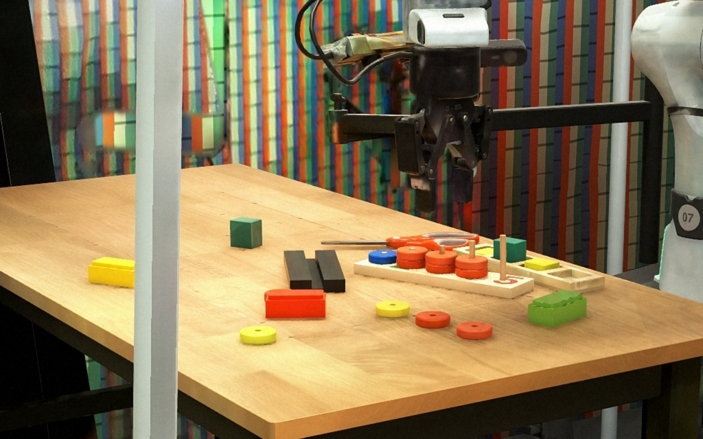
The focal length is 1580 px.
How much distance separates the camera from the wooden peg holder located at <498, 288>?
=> About 1.76 m from the camera.
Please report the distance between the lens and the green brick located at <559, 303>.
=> Looks like 1.64 m.
